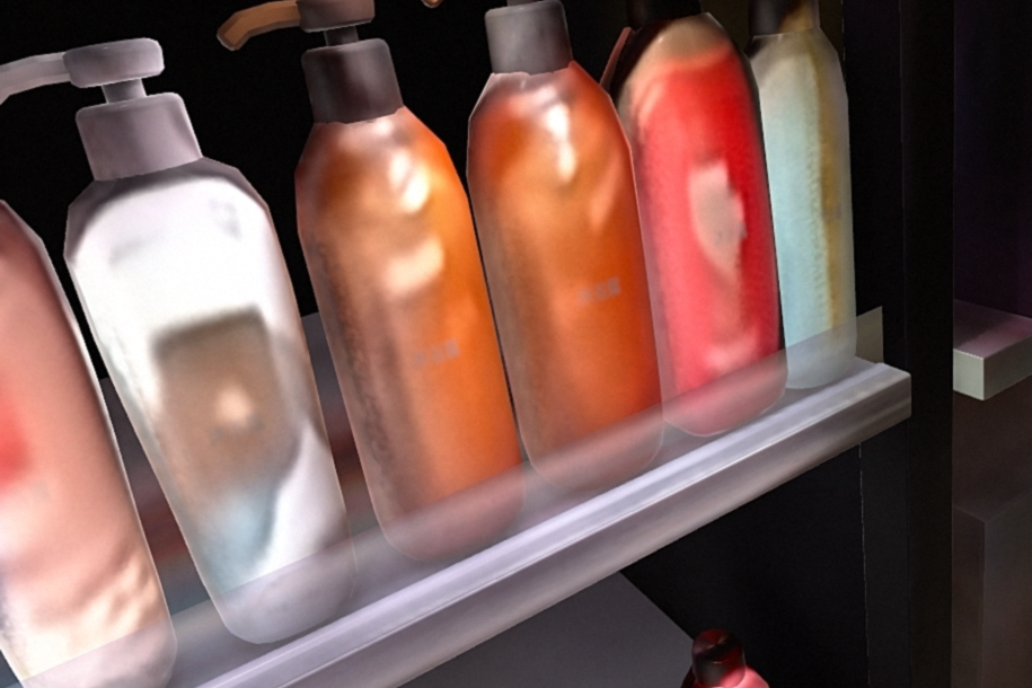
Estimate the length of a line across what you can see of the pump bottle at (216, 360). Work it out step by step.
Physical size ≈ 19.0 cm
Opposite edges: (90, 45), (296, 561)
Size in pixels = √((296 - 90)² + (561 - 45)²) = 556 px
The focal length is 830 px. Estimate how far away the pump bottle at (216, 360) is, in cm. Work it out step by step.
Depth = focal length · physical size / size in pixels = 830 · 19.0 / 556 = 28.4 cm
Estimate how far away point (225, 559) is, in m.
0.303
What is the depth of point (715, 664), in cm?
47.5
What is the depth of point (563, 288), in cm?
34.9
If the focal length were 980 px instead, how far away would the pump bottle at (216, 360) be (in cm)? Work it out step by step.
Depth = focal length · physical size / size in pixels = 980 · 19.0 / 556 = 33.5 cm
